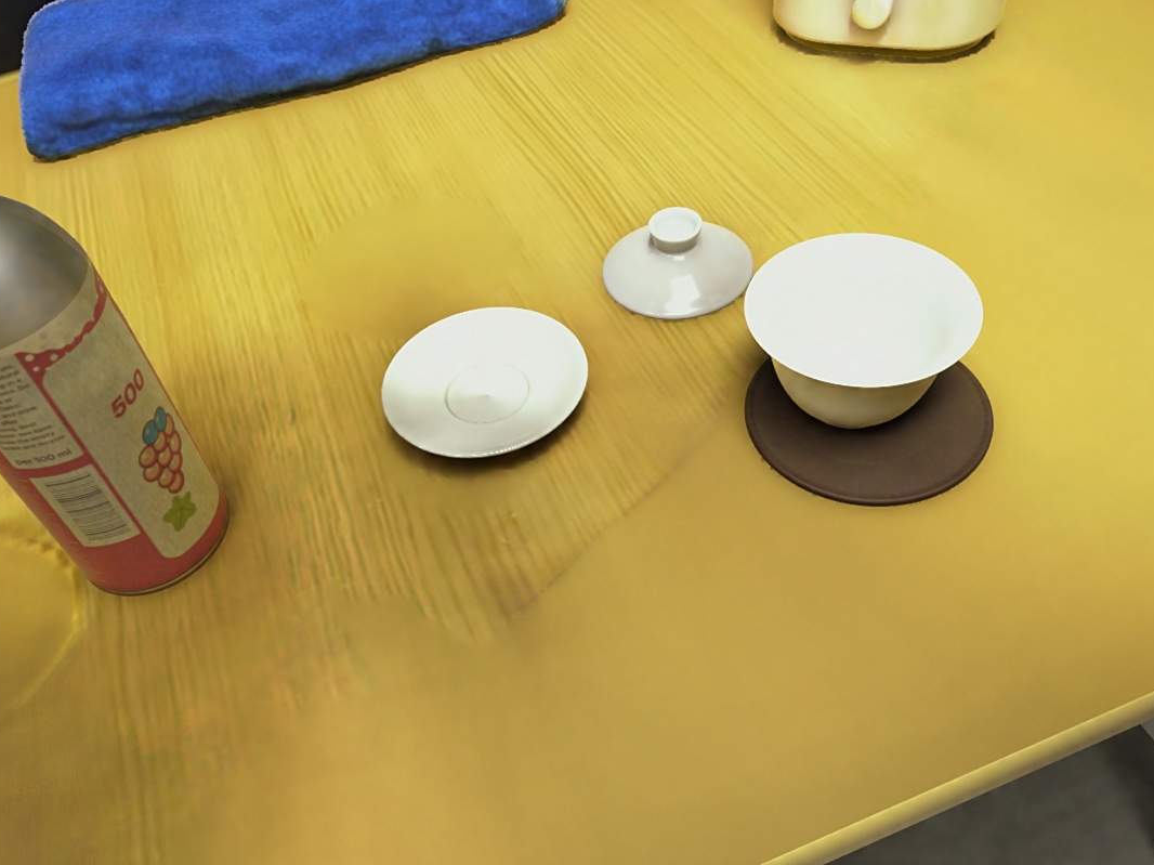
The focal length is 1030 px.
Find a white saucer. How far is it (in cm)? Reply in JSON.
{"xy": [527, 388], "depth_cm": 45.9}
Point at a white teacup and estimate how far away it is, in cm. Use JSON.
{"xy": [883, 327], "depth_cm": 43.2}
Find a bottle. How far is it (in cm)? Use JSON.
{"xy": [4, 362], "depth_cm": 32.3}
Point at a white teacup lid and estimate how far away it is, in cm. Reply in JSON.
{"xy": [695, 271], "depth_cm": 48.6}
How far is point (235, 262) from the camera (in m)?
0.56
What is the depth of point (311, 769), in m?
0.36
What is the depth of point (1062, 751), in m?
0.34
